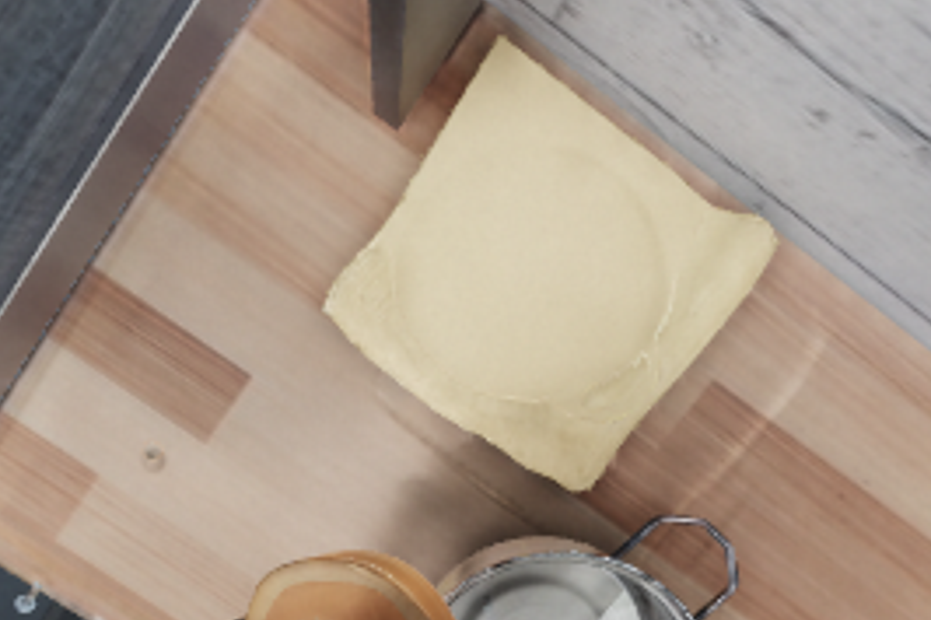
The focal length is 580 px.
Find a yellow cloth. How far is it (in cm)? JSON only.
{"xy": [614, 264], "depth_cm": 18.5}
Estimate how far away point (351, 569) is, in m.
0.113
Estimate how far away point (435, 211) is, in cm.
18.3
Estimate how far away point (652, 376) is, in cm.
18.7
